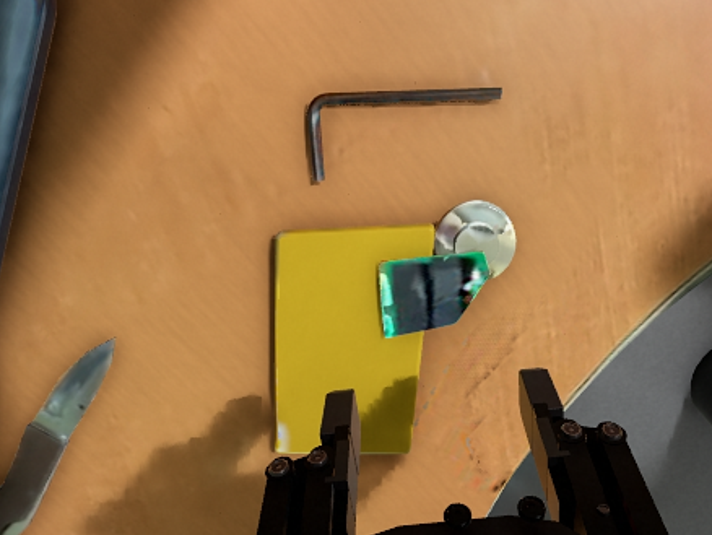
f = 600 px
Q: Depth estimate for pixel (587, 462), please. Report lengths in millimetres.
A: Approximately 140 millimeters
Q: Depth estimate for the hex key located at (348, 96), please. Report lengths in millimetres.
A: Approximately 212 millimeters
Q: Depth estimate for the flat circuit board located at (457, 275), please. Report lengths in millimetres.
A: Approximately 223 millimeters
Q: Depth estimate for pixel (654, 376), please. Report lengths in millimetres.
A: Approximately 732 millimeters
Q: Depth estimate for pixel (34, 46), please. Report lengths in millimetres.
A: Approximately 210 millimeters
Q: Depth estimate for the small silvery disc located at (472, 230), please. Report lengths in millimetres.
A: Approximately 220 millimeters
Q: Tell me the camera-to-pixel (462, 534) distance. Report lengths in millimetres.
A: Approximately 126 millimeters
